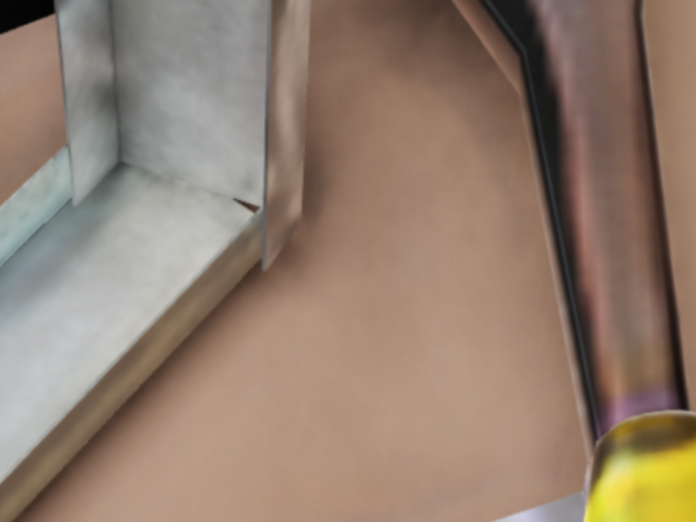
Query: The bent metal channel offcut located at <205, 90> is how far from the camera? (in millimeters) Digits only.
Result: 225
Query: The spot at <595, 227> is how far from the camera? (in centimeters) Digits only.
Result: 19.1
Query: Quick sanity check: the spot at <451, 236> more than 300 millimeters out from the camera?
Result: Nope
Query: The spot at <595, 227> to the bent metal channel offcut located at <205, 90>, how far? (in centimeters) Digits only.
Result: 6.8
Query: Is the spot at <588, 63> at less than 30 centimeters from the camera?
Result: Yep
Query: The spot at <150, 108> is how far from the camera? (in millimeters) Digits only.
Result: 232
